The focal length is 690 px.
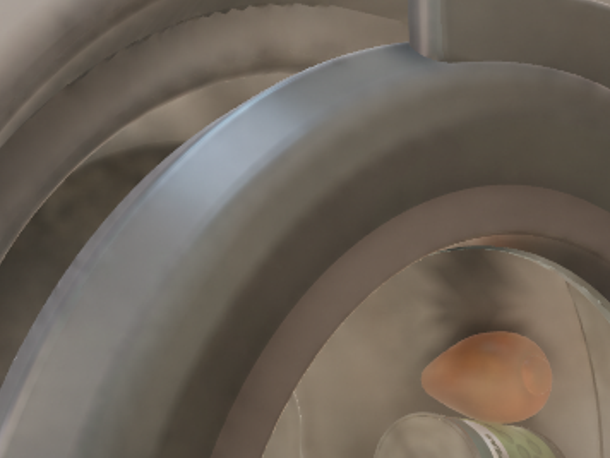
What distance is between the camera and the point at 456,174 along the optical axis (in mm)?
138

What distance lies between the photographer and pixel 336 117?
0.379ft

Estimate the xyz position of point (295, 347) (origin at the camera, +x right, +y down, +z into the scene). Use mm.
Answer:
(-2, 20, 114)

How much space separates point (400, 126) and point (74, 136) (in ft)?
0.210

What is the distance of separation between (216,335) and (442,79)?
0.064 meters

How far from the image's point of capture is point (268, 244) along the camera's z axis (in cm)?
10.3

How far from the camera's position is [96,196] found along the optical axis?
23.0 centimetres

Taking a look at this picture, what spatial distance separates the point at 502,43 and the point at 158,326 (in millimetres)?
91

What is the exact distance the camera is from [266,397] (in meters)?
0.109

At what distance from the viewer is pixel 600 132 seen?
15.6 cm

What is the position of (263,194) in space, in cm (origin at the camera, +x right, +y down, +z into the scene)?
(-0.7, -0.5, 10.4)

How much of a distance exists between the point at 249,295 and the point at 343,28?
0.348 ft

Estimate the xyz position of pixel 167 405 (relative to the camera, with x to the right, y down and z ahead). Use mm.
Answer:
(-19, 24, 90)

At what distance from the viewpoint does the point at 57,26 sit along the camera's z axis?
10.9cm

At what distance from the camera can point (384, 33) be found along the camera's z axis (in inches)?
7.70

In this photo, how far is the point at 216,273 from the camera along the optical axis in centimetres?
9.7
